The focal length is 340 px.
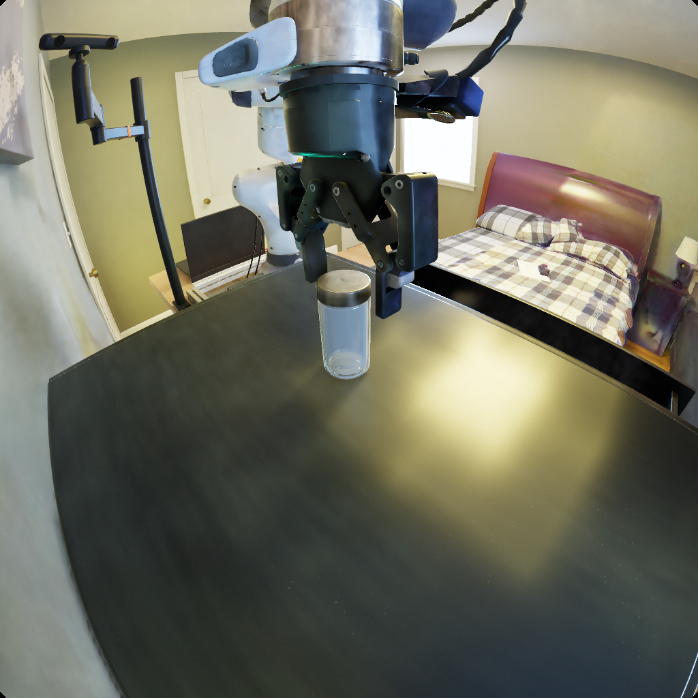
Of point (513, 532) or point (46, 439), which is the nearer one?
point (513, 532)

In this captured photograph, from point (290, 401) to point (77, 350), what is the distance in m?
0.623

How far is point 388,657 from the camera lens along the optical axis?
12.6 centimetres

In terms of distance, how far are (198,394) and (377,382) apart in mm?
169

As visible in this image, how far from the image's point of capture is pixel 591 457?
217 mm

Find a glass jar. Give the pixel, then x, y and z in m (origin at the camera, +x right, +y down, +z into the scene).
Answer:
(346, 362), at (-0.002, 0.012, 0.290)

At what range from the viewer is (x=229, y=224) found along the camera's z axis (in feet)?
3.954

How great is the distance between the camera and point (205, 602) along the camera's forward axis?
0.489 ft

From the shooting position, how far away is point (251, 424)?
10.49 inches

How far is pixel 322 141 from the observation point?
0.561 ft

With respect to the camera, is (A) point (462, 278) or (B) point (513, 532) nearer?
(B) point (513, 532)

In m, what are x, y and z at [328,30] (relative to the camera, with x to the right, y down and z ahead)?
(-0.011, -0.172, 0.124)

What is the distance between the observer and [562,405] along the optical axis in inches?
10.43

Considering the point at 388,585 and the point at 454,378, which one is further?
the point at 454,378

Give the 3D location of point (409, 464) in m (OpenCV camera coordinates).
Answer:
(0.044, 0.084, 0.232)

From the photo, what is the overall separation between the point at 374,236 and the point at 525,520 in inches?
8.41

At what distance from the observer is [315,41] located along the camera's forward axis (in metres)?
0.129

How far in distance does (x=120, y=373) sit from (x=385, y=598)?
0.345 metres
